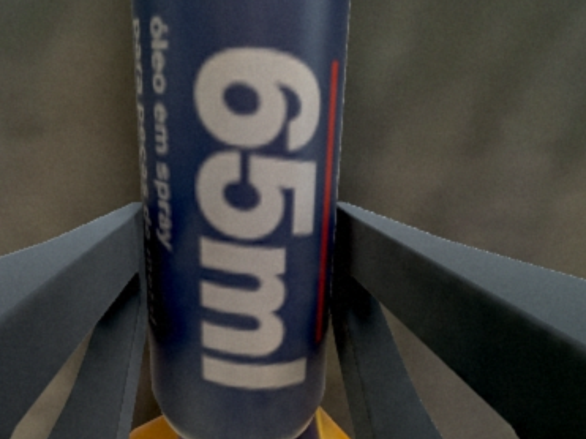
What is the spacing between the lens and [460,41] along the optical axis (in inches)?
4.10

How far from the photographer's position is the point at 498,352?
0.043m

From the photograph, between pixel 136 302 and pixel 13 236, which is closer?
pixel 136 302

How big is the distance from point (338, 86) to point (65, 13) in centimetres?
6.0

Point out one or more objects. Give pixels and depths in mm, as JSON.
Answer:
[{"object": "spray can", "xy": [234, 379], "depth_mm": 81}]

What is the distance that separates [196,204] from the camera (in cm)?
7.1

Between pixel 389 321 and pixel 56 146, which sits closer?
pixel 56 146

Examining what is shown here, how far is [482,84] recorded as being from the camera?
10.8 centimetres

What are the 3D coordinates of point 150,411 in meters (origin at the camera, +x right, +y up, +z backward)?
(-0.038, -0.050, -0.126)

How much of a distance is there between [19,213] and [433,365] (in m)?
0.107

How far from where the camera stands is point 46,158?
0.330 ft

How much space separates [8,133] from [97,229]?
54 millimetres

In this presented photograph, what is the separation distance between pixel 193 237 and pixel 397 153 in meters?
0.056

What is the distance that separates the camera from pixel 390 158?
0.111m

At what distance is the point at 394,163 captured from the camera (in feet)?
0.365

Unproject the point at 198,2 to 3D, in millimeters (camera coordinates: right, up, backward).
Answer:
(-13, 29, -61)

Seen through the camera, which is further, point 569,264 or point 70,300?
point 569,264

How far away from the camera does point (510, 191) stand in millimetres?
117
